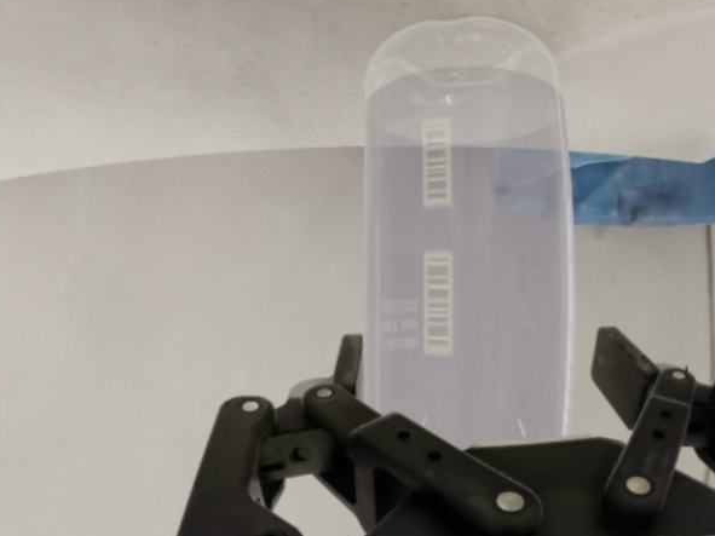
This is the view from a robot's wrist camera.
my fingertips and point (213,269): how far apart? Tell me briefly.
About 39.0 cm from point (213,269).

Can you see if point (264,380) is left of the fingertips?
yes

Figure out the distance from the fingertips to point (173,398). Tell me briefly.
Estimated at 39.7 cm.

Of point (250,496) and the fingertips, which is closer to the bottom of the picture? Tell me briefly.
Point (250,496) is closer to the bottom edge than the fingertips.

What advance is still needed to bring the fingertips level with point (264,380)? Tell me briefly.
30.5 cm ahead.

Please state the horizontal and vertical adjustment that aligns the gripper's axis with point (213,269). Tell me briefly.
You'd move 22.8 cm to the left and 6.9 cm down.

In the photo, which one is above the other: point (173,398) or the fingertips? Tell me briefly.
The fingertips appear above point (173,398) in the photo.

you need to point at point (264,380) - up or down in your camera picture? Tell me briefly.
Down, in the image.

